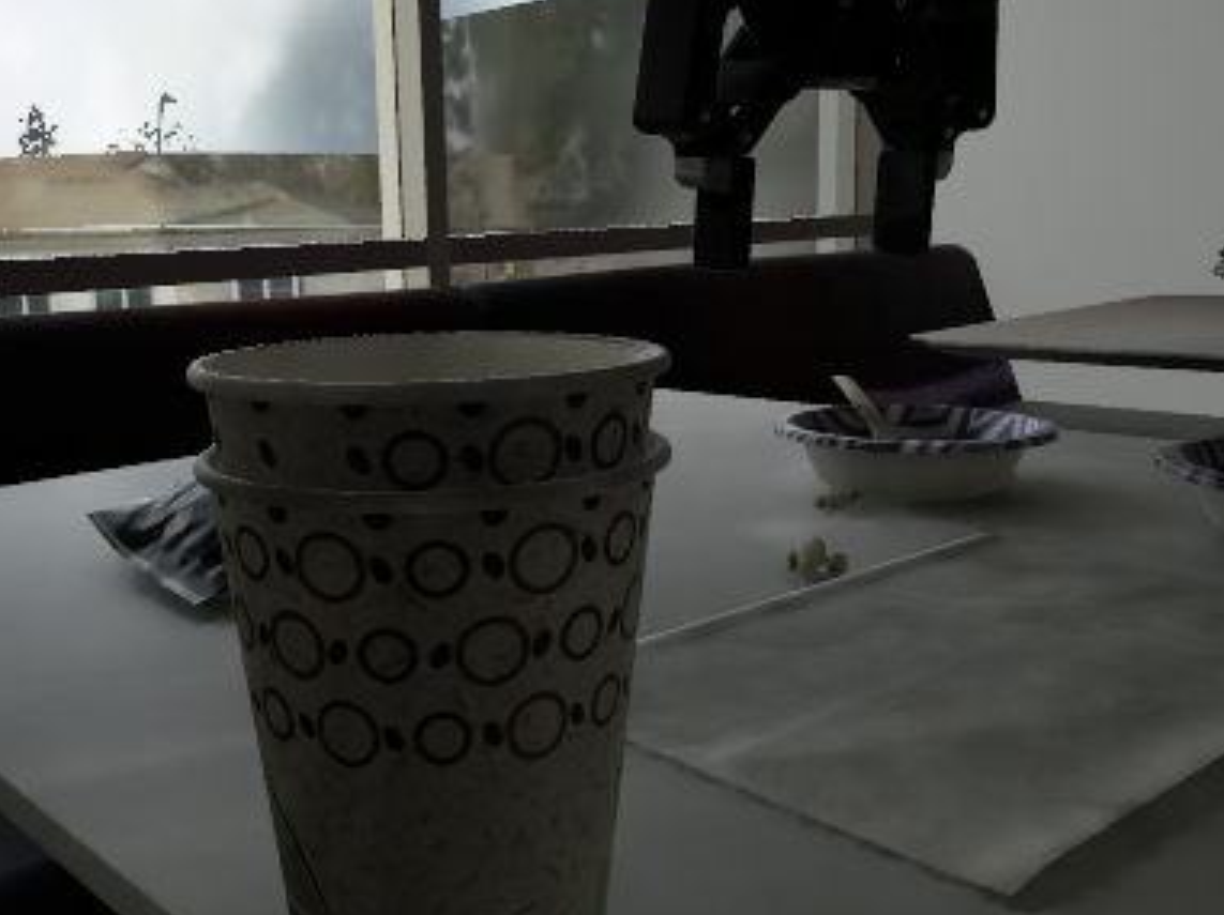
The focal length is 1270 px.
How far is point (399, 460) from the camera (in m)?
0.201
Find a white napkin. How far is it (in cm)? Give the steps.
Position in the image: (1039, 688)
Edge pixels: (646, 638), (1217, 760)
Apparent span = sqrt((1217 - 646)**2 + (760 - 638)**2) = 584 px
Real span ~ 17.8 cm
Distance = focal length * real span / apparent span = 1270 * 17.8 / 584 = 38.7 cm
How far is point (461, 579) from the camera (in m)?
0.204
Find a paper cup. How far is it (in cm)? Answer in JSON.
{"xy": [496, 614], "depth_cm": 20.7}
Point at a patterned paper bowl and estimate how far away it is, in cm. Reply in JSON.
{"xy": [843, 457], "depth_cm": 68.3}
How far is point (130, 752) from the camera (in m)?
0.386
